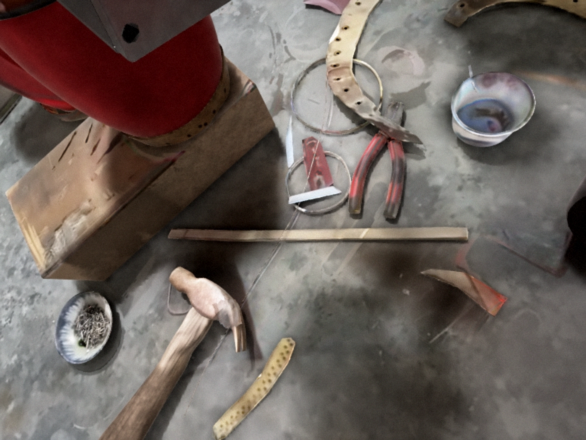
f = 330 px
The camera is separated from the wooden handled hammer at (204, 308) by 39.9 cm.
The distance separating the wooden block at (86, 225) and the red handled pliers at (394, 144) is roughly 40.0 cm.
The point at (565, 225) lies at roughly 36.0 cm from the camera.
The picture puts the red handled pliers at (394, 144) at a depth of 42.0 cm.
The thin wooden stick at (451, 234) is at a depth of 38.0 cm.
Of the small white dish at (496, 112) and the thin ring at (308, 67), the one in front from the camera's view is the small white dish.
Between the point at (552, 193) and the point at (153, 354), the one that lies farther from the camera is the point at (153, 354).
